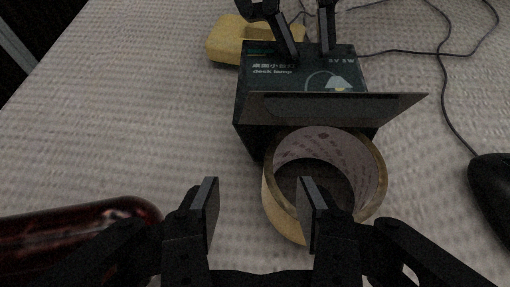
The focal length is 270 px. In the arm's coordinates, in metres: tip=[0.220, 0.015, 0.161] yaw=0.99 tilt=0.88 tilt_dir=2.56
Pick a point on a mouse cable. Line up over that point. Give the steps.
Mouse cable: at (448, 120)
Spot straight below the gripper: (257, 242)
Error right in the image: about 0.204 m
Error up in the image: about 0.124 m
Image right, in the arm's axes = (cos(yaw), sin(yaw)) = (cos(0.99), sin(0.99)) = (0.549, 0.836)
Image up, in the arm's axes = (-sin(yaw), cos(yaw)) = (-0.836, 0.549)
Move = error right * image right + error up * image up = 0.204 * (0.549, 0.836) + 0.124 * (-0.836, 0.549) = (0.008, 0.239) m
Target = tip + move = (0.220, 0.015) + (0.008, 0.239) = (0.228, 0.254) m
Distance to move = sqrt(0.008^2 + 0.239^2) = 0.239 m
Lined up before moving (within 0.02 m)? 0.239 >= 0.02, so no
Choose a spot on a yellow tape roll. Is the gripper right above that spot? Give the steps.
Yellow tape roll: at (361, 167)
Spot straight below the gripper: (257, 242)
Error right in the image: about 0.086 m
Error up in the image: about 0.052 m
Image right, in the arm's axes = (cos(yaw), sin(yaw)) = (cos(0.99), sin(0.99)) = (0.549, 0.836)
Image up, in the arm's axes = (-sin(yaw), cos(yaw)) = (-0.836, 0.549)
Move = error right * image right + error up * image up = 0.086 * (0.549, 0.836) + 0.052 * (-0.836, 0.549) = (0.004, 0.100) m
Target = tip + move = (0.220, 0.015) + (0.004, 0.100) = (0.224, 0.115) m
Distance to move = sqrt(0.004^2 + 0.100^2) = 0.100 m
Lined up (within 0.02 m)? 0.100 >= 0.02, so no
